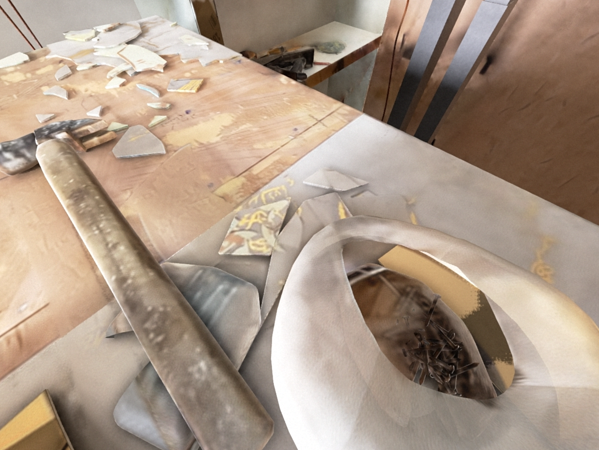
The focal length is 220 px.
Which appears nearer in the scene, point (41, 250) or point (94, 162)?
point (41, 250)

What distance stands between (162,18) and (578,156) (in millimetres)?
1487

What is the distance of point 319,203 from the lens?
17.5cm

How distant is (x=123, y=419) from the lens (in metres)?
0.10

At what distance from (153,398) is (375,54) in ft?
4.69

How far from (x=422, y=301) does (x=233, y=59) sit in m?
0.38

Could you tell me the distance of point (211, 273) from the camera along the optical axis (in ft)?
0.44

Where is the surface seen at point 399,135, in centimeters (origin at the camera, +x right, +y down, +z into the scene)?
(10.1, -9.1, 22.5)

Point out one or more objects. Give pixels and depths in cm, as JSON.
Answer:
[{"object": "patterned shard", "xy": [250, 224], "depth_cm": 16.3}, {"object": "cream shard", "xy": [145, 62], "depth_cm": 29.8}, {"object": "wooden handled hammer", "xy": [216, 419], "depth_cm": 8.1}]

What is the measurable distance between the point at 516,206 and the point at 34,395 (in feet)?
1.09

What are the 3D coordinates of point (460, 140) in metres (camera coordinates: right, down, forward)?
(0.819, -0.430, 1.128)

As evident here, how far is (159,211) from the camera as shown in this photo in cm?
17.3

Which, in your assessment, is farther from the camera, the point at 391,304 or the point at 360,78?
the point at 360,78

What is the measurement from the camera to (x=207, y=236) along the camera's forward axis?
0.16 m

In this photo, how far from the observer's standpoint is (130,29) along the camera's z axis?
1.188 feet

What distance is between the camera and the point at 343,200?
18.0cm

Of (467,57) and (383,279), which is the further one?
(467,57)

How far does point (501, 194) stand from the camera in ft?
0.60
